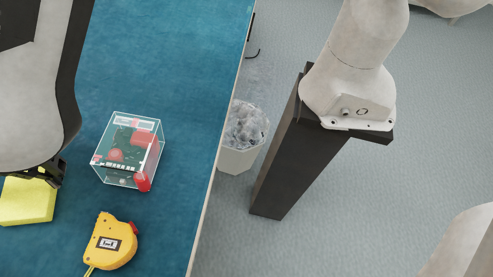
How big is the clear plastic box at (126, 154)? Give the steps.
Real size ≈ 12.7 cm
Edge pixels: (117, 185), (139, 115)
Size in the image = √((139 − 117)² + (185 − 115)²) = 73 px
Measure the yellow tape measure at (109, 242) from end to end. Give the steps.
Real size ≈ 6.9 cm
Edge pixels: (91, 236), (135, 252)
Size in the image = √((135 − 91)² + (252 − 236)²) = 47 px
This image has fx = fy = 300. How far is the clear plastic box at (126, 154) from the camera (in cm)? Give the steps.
Distance from the camera = focal length × real size / size in the image = 300 × 12.7 / 73 = 52.2 cm
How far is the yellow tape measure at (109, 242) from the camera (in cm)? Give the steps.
Distance from the camera = focal length × real size / size in the image = 300 × 6.9 / 47 = 44.0 cm
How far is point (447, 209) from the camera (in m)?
1.397
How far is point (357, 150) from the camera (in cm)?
150.3
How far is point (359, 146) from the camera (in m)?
1.516
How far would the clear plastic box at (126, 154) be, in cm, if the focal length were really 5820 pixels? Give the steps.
Distance from the camera = focal length × real size / size in the image = 5820 × 12.7 / 73 = 1012.5 cm
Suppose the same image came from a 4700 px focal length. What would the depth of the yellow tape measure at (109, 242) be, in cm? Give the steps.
Distance from the camera = focal length × real size / size in the image = 4700 × 6.9 / 47 = 690.0 cm
